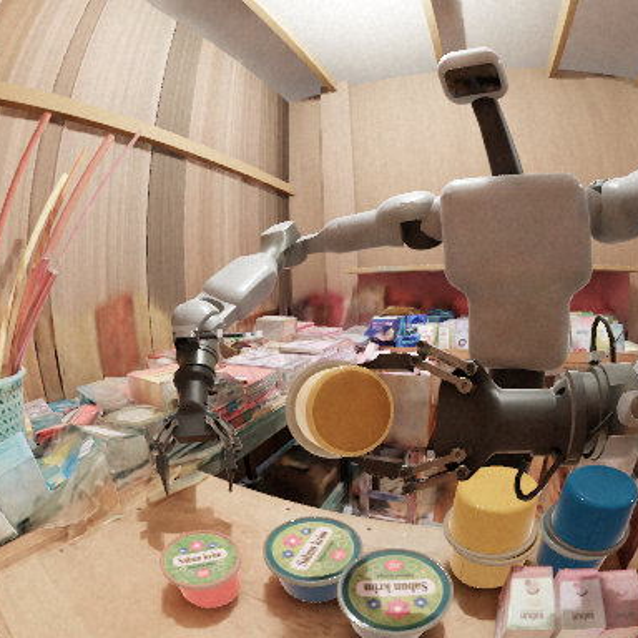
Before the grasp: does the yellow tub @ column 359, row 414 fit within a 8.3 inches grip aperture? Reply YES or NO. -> YES.
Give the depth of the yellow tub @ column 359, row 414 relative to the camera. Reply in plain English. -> It's about 10.2 inches away.
